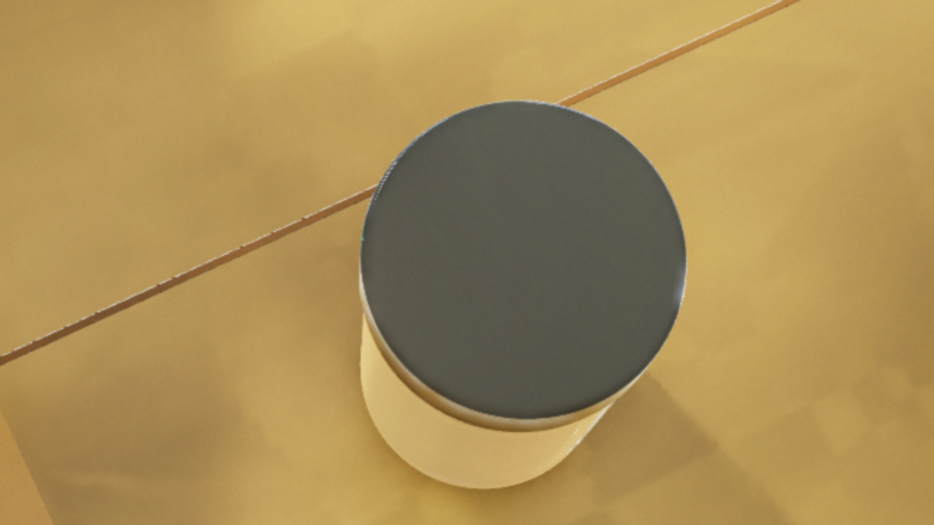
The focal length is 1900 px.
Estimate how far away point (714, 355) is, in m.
0.344
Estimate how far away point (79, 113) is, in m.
0.342
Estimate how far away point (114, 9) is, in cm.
34.6
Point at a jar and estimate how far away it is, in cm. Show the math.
Pixel: (476, 296)
Opposite edges: (360, 294), (684, 294)
Apparent span = 684 − 360 = 324 px
True span ≈ 4.3 cm
Depth = focal length × true span / apparent span = 1900 × 4.3 / 324 = 25.2 cm
